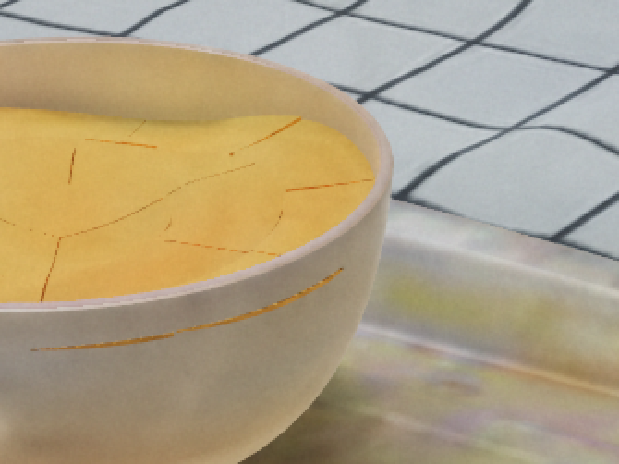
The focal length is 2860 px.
**Question:** What's the depth of point 436,422 in this frame?
**Answer:** about 51.4 centimetres

**Question:** What's the depth of point 267,106 in this frame?
**Answer:** about 52.8 centimetres

**Question:** What's the depth of point 165,363 in this frame?
**Answer:** about 44.4 centimetres

**Question:** What's the depth of point 342,285 in this frame?
**Answer:** about 46.5 centimetres

**Question:** What's the depth of point 145,283 in this frame?
**Answer:** about 46.3 centimetres

**Question:** What's the depth of point 344,213 in this frame?
**Answer:** about 48.2 centimetres

**Question:** From the camera, how far is point 533,45?
**Answer:** about 70.0 centimetres

